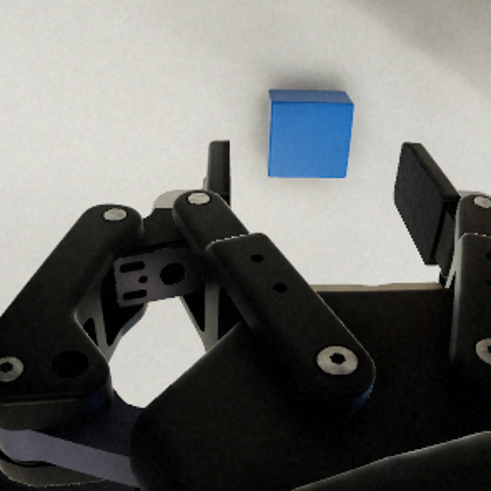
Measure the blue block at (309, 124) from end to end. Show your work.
True span ≈ 3.1 cm
Opposite edges: (308, 177), (310, 90)
Span in pixels = √((310 − 308)² + (177 − 90)²) = 87 px
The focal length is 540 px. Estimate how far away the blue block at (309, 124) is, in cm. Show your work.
Distance = focal length × true span ÷ span in pixels = 540 × 3.1 ÷ 87 = 19.2 cm
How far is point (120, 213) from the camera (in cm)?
11.7
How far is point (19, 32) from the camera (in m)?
0.188
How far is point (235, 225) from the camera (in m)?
0.112
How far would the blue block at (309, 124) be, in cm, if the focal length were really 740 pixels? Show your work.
Distance = focal length × true span ÷ span in pixels = 740 × 3.1 ÷ 87 = 26.4 cm
